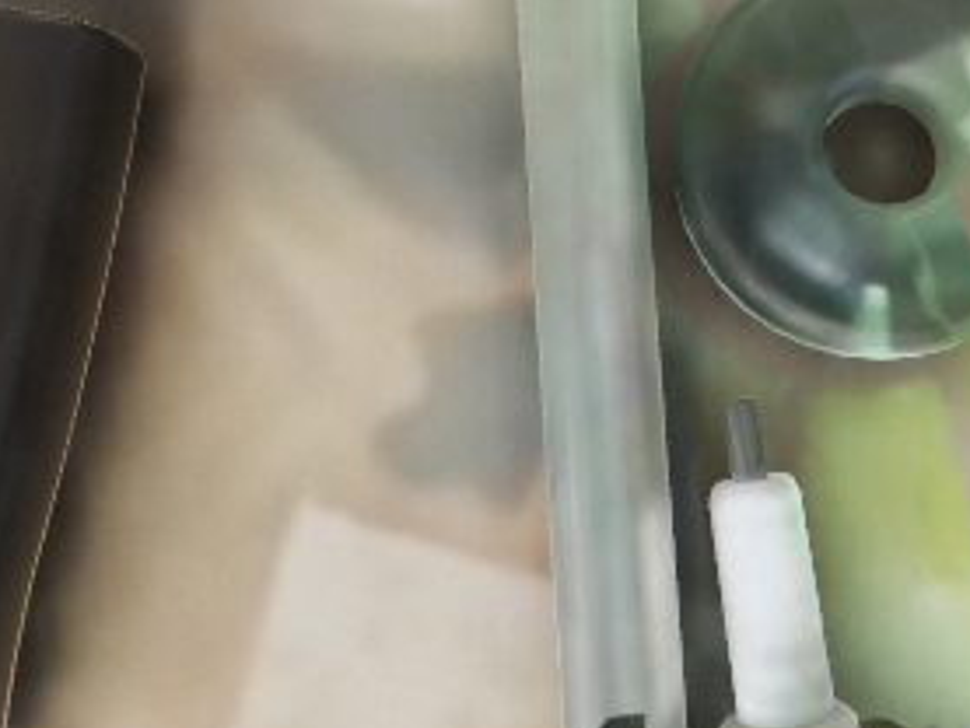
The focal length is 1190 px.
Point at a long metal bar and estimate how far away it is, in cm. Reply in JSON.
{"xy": [611, 607], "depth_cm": 12.0}
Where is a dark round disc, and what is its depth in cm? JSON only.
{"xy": [775, 187], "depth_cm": 12.4}
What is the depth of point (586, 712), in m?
0.120
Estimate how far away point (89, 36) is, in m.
0.128
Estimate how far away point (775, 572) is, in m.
0.120
